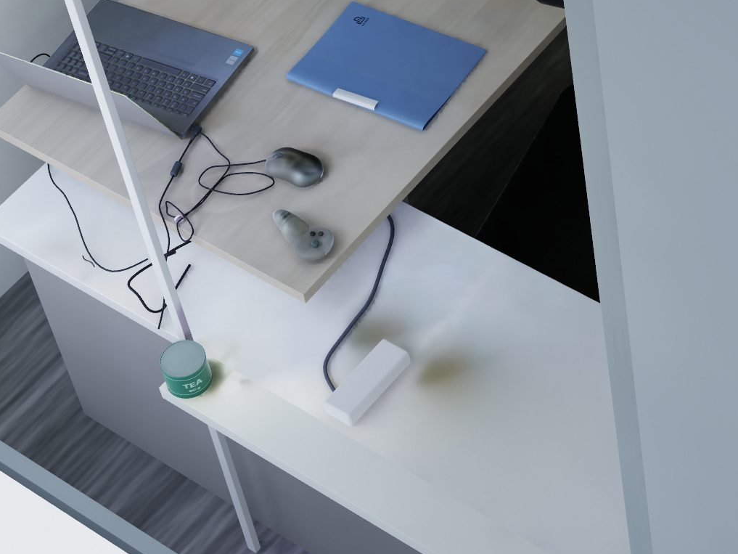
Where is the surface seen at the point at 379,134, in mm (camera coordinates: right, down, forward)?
(20, -262, 4662)

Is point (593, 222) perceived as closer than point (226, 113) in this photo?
Yes

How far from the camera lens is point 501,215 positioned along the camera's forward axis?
504.9 centimetres

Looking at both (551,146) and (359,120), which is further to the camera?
(551,146)

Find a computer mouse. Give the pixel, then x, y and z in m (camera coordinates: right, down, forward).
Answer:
(290,163), at (-0.143, -0.206, 4.601)

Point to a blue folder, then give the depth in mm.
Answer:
(374, 61), 4779 mm

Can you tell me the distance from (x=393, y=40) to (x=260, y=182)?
411mm

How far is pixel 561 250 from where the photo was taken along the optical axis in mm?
4970

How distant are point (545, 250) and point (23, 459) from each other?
117.6 centimetres

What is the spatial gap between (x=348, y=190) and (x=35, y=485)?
1.07 meters

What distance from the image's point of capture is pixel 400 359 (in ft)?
14.40

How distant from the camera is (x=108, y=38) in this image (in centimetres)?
490.7

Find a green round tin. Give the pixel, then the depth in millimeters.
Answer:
(201, 383), 4427 millimeters

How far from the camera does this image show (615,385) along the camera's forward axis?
327.3 centimetres

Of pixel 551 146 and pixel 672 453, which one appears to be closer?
pixel 672 453

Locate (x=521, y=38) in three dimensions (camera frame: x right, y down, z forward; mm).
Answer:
(288, -449, 4766)

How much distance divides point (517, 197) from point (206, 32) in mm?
713

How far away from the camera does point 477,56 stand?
474.6 cm

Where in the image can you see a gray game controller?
(297, 231)

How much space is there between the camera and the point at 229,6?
4.94 meters

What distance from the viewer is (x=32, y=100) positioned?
4852 millimetres
